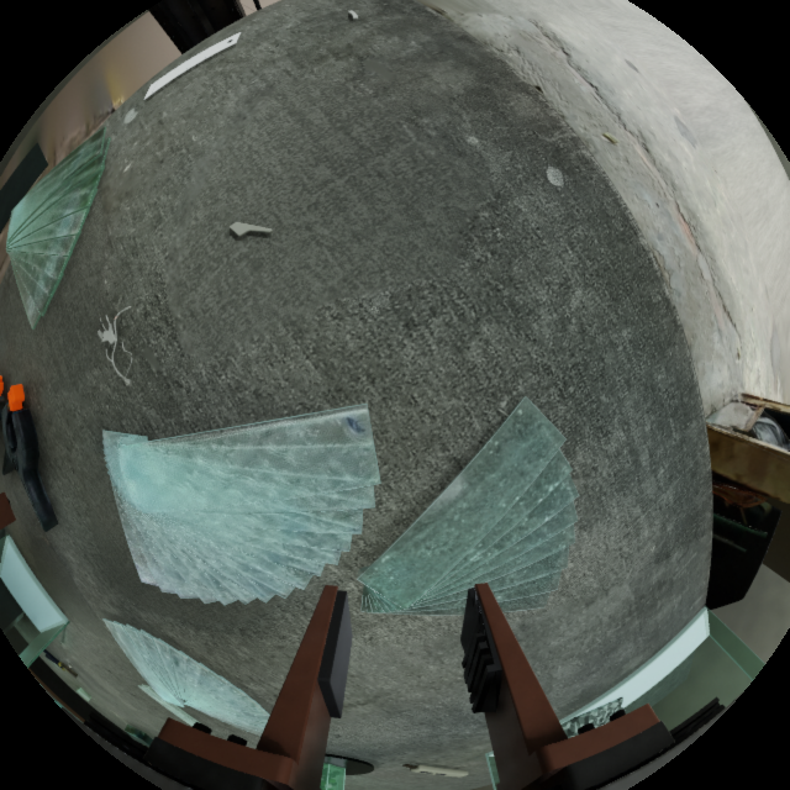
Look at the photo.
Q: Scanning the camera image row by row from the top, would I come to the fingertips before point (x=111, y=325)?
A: no
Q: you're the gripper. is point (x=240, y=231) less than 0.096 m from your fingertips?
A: no
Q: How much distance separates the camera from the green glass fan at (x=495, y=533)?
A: 0.169 m
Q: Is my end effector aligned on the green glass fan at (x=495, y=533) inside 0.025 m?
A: no
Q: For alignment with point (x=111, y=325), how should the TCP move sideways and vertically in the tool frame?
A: left: 0.200 m / up: 0.112 m
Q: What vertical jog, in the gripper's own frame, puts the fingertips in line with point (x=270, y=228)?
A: up: 0.156 m
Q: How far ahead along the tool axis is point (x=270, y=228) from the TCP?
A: 0.083 m
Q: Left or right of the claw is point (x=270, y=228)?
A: left
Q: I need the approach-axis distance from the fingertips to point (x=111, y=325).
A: 0.081 m
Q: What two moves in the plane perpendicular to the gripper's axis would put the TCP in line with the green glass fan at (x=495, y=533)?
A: right: 0.056 m / down: 0.020 m
